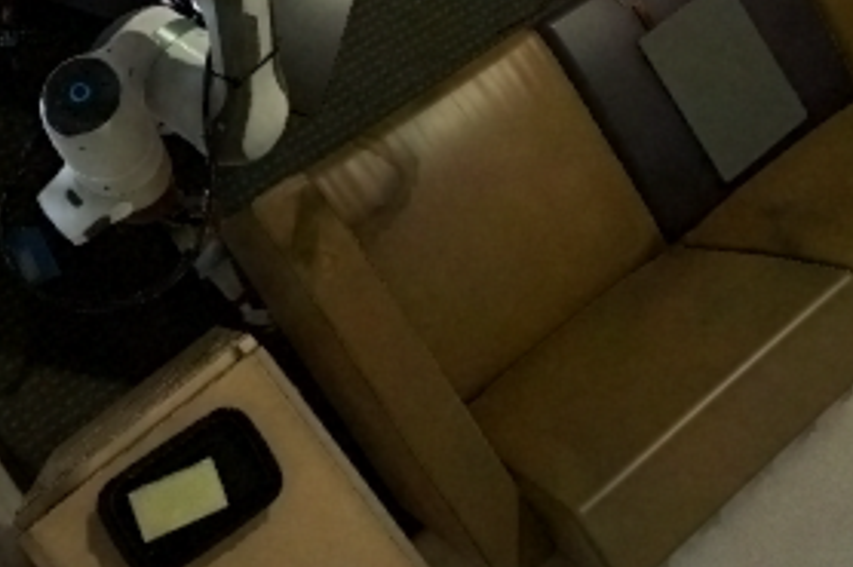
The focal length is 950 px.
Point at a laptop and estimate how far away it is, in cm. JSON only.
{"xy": [728, 96], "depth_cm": 187.5}
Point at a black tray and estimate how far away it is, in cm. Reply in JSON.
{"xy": [228, 442], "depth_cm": 129.0}
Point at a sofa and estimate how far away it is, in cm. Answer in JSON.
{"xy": [750, 363], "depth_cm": 137.1}
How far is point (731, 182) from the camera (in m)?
1.898
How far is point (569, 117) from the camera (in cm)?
179.4
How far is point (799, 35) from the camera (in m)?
1.955
